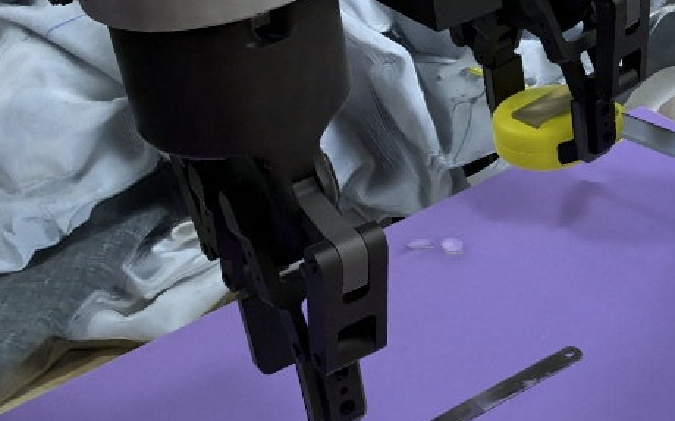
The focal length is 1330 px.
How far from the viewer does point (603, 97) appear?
668 mm

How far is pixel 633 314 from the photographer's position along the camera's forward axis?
2.169 feet

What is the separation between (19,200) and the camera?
990 millimetres

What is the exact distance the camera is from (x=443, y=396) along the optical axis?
0.64m

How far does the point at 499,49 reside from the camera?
73.6 centimetres

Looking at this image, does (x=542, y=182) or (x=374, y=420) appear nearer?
(x=374, y=420)

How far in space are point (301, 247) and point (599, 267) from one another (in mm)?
289

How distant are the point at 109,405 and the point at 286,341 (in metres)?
0.19

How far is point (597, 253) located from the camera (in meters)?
0.71

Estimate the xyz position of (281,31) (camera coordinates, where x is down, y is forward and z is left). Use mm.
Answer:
(-55, 410, 17)

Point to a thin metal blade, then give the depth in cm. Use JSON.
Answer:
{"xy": [559, 361], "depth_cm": 64.1}

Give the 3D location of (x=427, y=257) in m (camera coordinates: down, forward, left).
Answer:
(0.026, 0.739, -0.050)

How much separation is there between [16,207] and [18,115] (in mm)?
68

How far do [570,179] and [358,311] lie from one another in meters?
0.37

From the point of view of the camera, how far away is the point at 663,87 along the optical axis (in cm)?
94.2

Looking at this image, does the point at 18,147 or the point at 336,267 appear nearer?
the point at 336,267

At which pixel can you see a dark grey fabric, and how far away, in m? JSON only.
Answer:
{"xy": [11, 319], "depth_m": 0.964}

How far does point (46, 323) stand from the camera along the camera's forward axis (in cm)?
94.8

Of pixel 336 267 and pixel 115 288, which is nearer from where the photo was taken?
pixel 336 267
